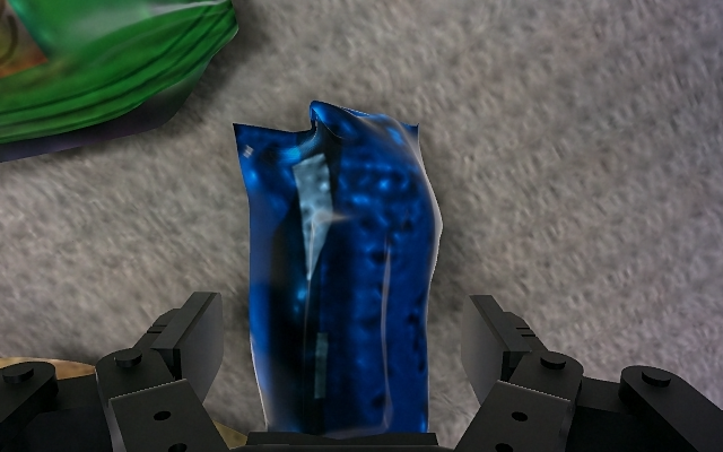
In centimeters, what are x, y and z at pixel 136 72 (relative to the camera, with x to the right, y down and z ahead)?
(-5.6, -3.8, 13.1)

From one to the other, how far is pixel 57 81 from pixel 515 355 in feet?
0.406

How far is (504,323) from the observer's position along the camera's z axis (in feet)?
0.424

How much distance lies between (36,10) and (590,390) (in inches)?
5.65

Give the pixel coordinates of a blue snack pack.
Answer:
(351, 249)

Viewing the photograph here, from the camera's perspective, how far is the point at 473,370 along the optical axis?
0.140 metres

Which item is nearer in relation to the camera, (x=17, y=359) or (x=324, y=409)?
(x=324, y=409)

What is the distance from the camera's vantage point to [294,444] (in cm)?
8.4

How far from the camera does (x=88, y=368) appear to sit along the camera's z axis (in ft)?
0.525

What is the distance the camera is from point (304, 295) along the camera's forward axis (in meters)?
0.128

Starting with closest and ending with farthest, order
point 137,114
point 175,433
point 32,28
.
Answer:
point 175,433
point 32,28
point 137,114

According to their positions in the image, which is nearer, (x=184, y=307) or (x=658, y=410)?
(x=658, y=410)

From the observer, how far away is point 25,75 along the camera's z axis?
4.82 inches

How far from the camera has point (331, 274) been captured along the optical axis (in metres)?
0.126

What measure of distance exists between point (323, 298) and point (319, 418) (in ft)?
0.100

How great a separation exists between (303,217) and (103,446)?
0.204 feet

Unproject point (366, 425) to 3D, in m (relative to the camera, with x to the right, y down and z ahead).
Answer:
(0.001, 0.050, 0.131)

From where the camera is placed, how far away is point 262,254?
0.136 m
